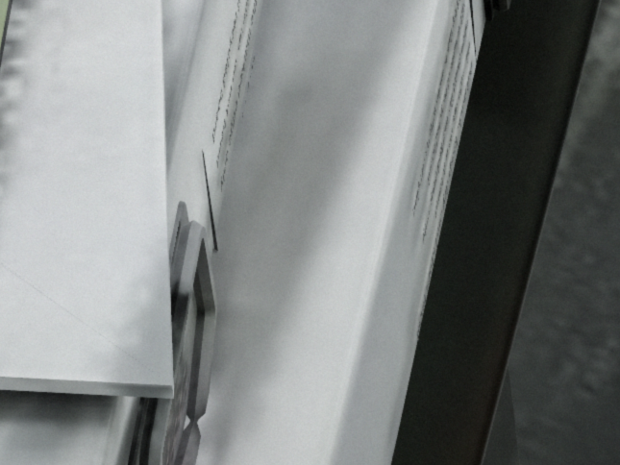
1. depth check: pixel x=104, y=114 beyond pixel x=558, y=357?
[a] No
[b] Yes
a
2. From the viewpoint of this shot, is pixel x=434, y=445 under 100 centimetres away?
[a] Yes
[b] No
a
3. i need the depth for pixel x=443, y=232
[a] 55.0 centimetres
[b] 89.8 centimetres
a
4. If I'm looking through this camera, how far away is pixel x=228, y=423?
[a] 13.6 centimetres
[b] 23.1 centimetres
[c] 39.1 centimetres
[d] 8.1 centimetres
c
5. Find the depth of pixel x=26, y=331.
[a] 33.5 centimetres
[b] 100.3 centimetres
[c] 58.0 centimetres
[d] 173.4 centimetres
a
